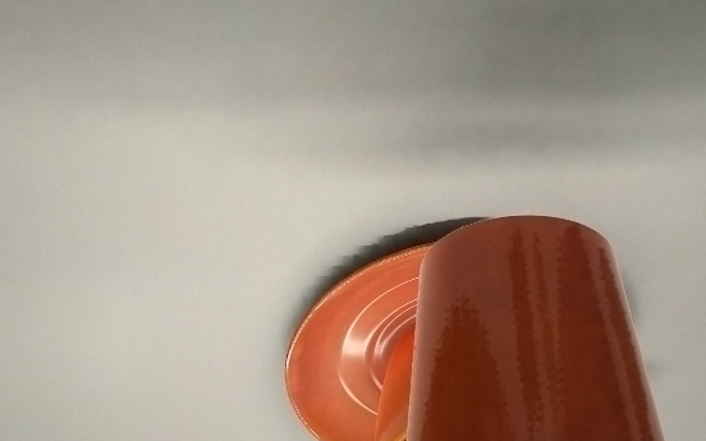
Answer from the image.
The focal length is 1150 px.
1. depth of the point at (512, 246)
16.8cm
2. Between the point at (166, 331) and the point at (628, 90), which is at greater depth?
The point at (166, 331)
3. Say whether the point at (193, 27) is located less than 61cm from the camera that shot this.
Yes
